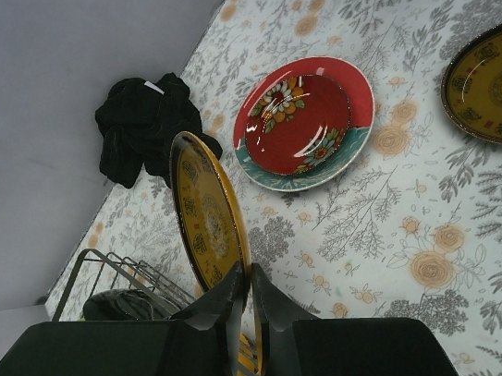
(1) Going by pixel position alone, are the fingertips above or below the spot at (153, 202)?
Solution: Below
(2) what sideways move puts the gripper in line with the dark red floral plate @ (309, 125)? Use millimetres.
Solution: Right 91 millimetres
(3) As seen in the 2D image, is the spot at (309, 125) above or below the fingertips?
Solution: Above
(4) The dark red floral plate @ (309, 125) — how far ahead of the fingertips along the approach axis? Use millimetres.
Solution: Approximately 249 millimetres
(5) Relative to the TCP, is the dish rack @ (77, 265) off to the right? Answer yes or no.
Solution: No
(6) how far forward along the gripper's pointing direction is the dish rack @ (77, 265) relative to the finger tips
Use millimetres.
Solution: Approximately 120 millimetres
